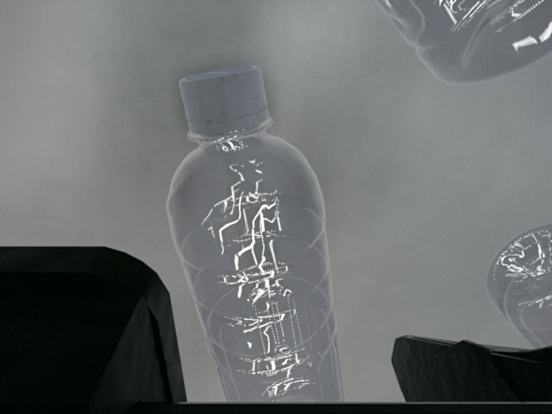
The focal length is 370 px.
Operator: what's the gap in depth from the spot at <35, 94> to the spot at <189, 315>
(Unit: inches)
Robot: Approx. 2.4 inches.
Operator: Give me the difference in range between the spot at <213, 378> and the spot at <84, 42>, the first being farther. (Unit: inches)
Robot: Approx. 3.7 inches.
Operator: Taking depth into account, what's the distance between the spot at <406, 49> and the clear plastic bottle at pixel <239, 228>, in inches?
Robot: Approx. 4.4 inches.
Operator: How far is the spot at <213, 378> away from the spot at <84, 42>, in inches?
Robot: Approx. 8.4 inches.
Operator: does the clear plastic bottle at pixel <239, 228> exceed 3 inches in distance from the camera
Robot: Yes.
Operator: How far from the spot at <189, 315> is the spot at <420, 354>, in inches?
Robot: Approx. 5.9 inches.
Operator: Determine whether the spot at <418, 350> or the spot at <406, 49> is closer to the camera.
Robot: The spot at <418, 350>.
